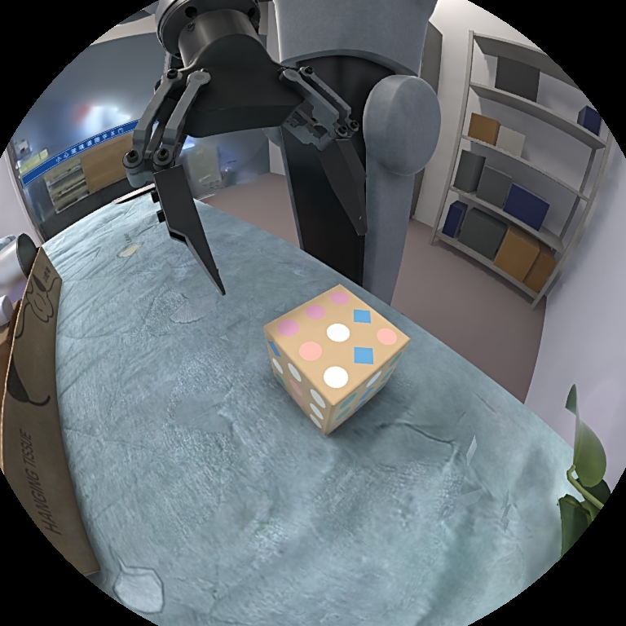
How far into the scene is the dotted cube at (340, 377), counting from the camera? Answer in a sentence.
The dotted cube at (340, 377) sits about 4.1 in away.
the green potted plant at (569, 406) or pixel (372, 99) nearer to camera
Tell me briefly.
The green potted plant at (569, 406), I think.
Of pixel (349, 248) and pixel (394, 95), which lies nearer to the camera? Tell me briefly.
Going with pixel (394, 95).
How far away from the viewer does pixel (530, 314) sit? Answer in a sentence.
Pixel (530, 314) sits about 49.7 in away.
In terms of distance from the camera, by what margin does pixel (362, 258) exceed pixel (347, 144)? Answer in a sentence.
That's about 11.5 in.
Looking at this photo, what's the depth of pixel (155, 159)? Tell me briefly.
2.7 in.
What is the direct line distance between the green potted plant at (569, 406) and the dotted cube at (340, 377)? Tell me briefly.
Roughly 5.7 in in a straight line.
